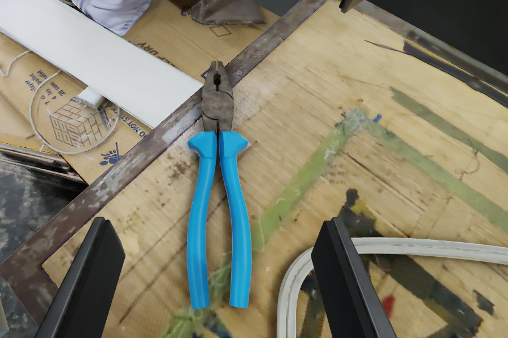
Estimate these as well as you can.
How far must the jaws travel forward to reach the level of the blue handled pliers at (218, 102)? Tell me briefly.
I'd say 14.8 centimeters.
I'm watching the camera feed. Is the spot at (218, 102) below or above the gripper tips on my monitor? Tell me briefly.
In the shot, the spot at (218, 102) is above the gripper tips.
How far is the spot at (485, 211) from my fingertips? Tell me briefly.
About 24.0 centimeters from the spot at (485, 211).
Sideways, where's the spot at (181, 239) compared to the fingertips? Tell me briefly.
Approximately 3.1 centimeters left.
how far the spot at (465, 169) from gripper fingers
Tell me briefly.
roughly 24.4 centimeters
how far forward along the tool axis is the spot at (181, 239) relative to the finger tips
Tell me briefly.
About 5.0 centimeters.
